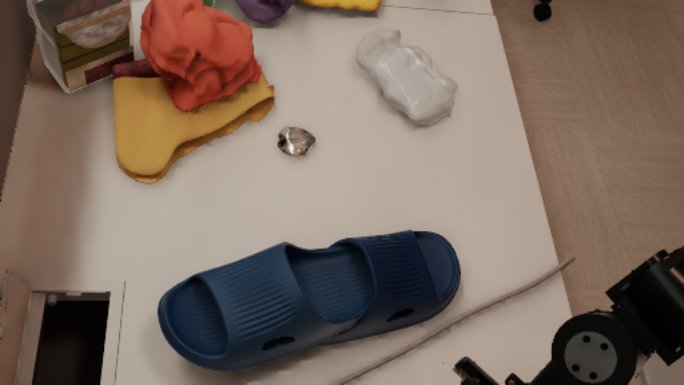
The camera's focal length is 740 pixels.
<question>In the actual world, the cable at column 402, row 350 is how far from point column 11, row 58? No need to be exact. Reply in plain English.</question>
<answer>Measured in 3D, the distance from the cable at column 402, row 350 to point column 11, row 58 is 58 centimeters.</answer>
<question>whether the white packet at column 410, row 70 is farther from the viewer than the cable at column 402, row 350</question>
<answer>yes</answer>
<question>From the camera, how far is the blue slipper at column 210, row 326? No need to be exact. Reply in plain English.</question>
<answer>The blue slipper at column 210, row 326 is at a depth of 79 centimeters.</answer>
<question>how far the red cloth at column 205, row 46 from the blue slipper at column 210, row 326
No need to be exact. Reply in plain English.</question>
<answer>The red cloth at column 205, row 46 and the blue slipper at column 210, row 326 are 36 centimeters apart.</answer>
